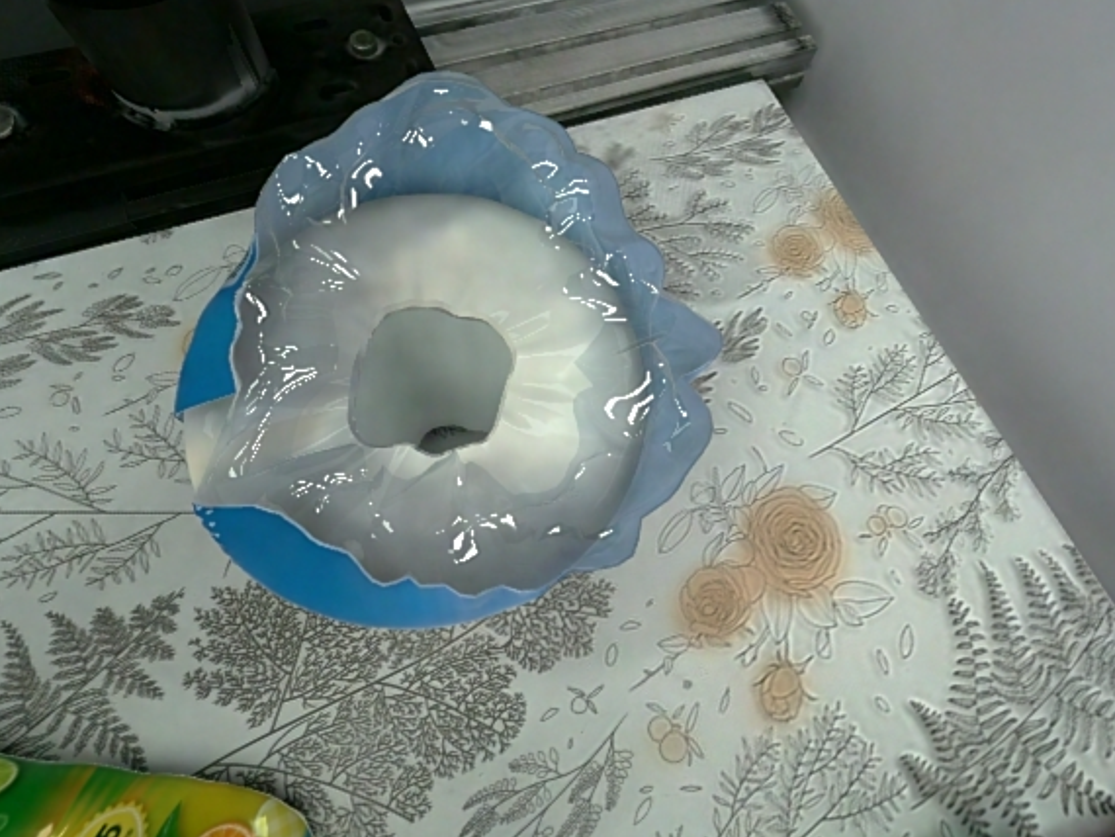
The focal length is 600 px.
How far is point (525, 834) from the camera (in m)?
0.198
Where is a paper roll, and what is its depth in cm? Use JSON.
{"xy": [278, 397], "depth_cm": 11.9}
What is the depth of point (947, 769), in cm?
22.4
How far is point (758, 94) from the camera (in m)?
0.329
